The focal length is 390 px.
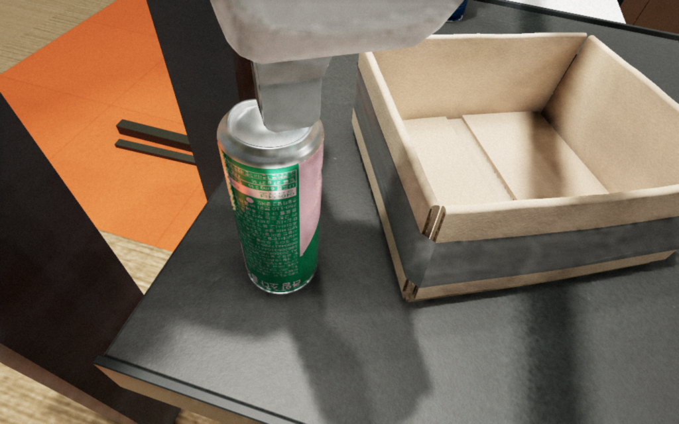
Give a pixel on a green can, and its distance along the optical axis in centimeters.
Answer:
(266, 185), 18.3 centimeters

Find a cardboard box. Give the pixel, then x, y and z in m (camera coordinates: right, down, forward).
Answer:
(450, 200), at (0.093, -0.010, 0.325)

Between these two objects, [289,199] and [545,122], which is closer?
[289,199]

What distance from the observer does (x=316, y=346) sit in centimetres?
25.3

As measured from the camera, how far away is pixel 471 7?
0.591 meters

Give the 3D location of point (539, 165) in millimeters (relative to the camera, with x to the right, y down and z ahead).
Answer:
(185, -43, 359)

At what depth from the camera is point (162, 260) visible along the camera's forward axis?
1.069m

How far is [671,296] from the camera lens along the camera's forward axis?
297mm

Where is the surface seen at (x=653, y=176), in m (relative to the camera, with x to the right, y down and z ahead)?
(0.247, -0.028, 0.306)

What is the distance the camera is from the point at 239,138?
183 mm

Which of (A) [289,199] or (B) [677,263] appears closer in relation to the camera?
(A) [289,199]

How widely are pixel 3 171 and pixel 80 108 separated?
1.346 metres

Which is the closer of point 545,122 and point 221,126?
point 221,126

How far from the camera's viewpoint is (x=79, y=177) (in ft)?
4.044

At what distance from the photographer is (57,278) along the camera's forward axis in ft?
1.360

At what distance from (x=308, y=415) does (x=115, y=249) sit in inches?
41.16

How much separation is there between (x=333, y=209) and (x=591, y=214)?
0.598 ft

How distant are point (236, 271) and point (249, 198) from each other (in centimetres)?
10.7

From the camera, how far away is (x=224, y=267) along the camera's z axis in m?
0.284
